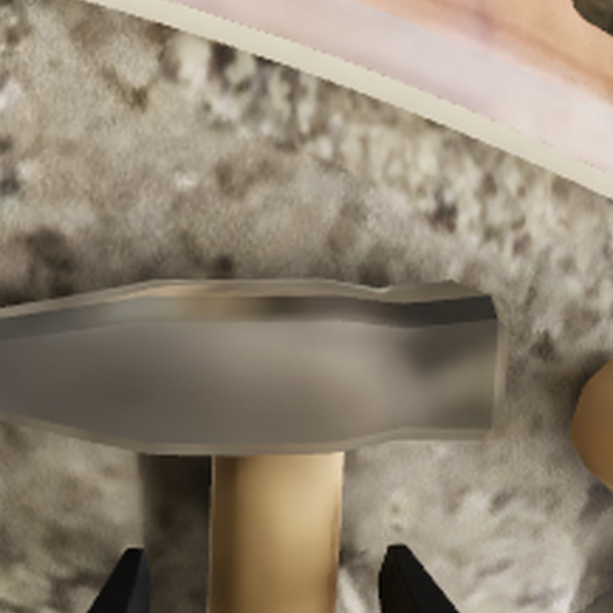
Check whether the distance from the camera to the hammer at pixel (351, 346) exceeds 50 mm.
Yes.

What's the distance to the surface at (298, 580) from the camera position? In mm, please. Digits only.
98

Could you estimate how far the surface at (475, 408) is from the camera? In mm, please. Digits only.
89

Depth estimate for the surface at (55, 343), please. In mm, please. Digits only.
81

